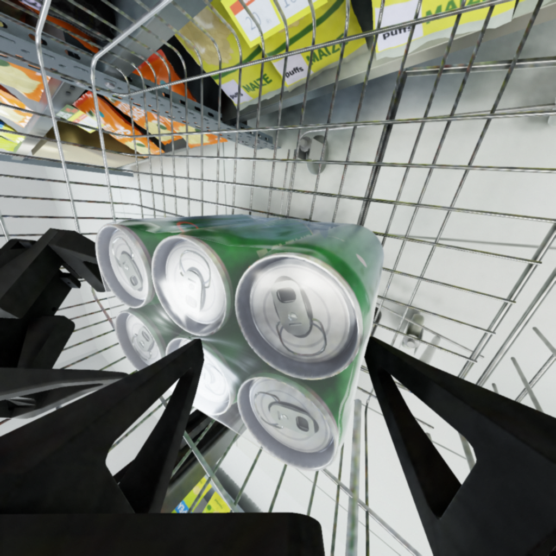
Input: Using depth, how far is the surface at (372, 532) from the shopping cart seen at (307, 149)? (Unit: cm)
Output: roughly 149.5 cm
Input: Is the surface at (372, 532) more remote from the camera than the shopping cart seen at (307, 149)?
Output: yes
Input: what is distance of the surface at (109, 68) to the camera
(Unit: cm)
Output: roughly 34.1 cm
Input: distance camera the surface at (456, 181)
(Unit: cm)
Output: roughly 49.0 cm
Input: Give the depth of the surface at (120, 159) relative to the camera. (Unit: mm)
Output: roughly 1083 mm
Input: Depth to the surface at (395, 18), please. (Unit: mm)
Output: roughly 279 mm
